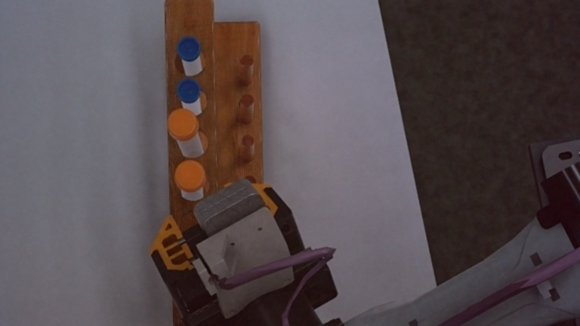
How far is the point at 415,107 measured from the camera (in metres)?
2.109

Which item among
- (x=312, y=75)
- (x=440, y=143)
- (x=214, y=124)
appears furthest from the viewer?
(x=440, y=143)

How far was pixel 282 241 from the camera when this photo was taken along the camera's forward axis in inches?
49.83

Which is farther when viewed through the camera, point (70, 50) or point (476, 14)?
point (476, 14)

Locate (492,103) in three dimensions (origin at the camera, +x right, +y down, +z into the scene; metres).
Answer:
(0.214, -0.063, 2.111)

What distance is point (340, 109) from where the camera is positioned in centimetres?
149.5

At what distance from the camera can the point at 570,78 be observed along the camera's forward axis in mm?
2118

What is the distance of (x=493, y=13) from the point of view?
2130 millimetres

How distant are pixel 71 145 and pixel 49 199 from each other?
0.044m

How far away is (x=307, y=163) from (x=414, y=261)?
108mm

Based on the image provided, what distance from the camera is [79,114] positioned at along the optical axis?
1491 millimetres

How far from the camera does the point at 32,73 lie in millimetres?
1496

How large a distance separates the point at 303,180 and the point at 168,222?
6.35 inches

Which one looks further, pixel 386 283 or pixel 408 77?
pixel 408 77

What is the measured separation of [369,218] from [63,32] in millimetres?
270

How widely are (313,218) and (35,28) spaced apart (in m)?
0.253

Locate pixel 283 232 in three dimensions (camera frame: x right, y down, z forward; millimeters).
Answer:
(-4, 46, 1313)

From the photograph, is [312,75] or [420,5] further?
[420,5]

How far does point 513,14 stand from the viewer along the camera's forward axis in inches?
83.85

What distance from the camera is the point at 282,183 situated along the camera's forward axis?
1.484 metres

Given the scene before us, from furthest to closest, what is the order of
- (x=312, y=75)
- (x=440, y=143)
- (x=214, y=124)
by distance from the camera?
(x=440, y=143), (x=312, y=75), (x=214, y=124)

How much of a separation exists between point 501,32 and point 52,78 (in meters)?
0.752

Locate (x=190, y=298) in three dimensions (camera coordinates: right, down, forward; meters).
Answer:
(-0.064, 0.088, 1.295)
